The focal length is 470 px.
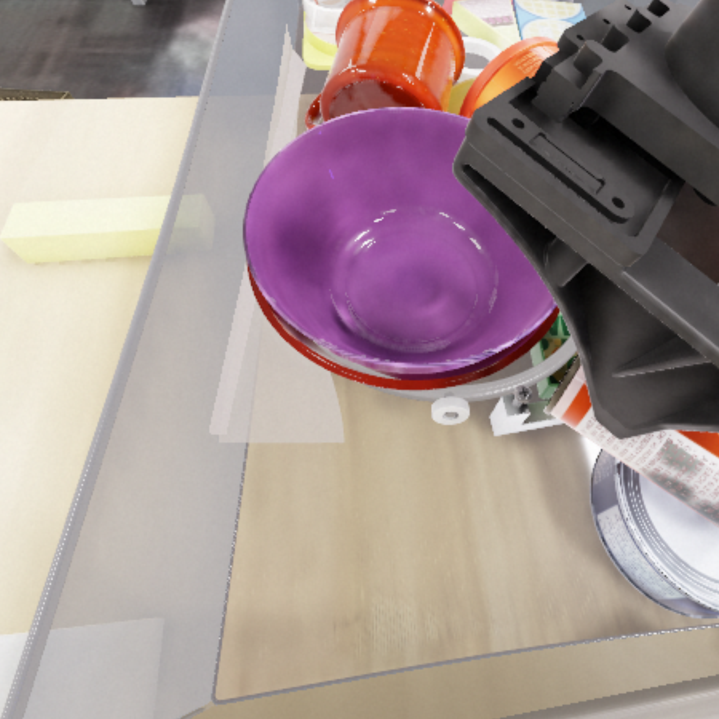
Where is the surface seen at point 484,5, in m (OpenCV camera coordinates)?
(0.116, -0.325, 0.366)

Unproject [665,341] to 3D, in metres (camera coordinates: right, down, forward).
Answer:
(0.086, -0.006, 0.119)

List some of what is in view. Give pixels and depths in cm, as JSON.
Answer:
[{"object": "yellow block", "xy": [139, 229], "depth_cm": 28.3}]

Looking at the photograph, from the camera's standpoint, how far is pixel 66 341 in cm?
28.7

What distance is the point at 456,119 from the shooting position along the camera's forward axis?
24.3 centimetres

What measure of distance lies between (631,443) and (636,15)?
0.475ft

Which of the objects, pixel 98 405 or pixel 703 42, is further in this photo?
pixel 98 405

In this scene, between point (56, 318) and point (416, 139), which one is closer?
point (416, 139)

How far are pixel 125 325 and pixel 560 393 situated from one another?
0.759 feet

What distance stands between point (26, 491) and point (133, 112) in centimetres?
25.9

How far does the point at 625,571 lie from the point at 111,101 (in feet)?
1.450

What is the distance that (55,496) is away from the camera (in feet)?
0.842

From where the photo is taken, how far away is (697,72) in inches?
3.41

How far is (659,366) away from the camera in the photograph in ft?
0.382

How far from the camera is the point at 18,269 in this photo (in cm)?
30.7

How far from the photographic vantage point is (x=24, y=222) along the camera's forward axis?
28.8cm

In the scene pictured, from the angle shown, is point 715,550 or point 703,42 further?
point 715,550

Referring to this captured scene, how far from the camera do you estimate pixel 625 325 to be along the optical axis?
0.126 meters
